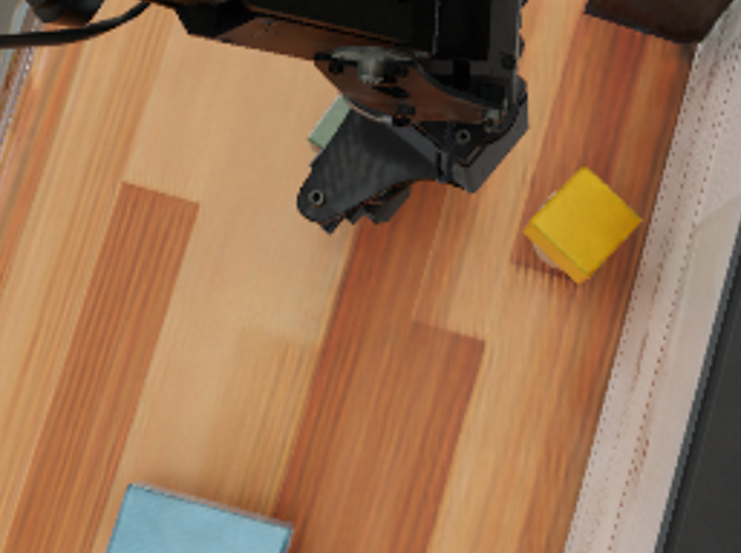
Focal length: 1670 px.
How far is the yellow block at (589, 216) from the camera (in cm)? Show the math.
Real size: about 3.2 cm
Edge pixels: (550, 256), (613, 193)
Size in pixels = sqrt((613 - 550)^2 + (256 - 193)^2) = 89 px
Distance = focal length * real size / size in pixels = 1670 * 3.2 / 89 = 60.0 cm
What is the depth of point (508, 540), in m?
0.632
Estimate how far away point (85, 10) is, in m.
0.352
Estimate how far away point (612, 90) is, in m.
0.660
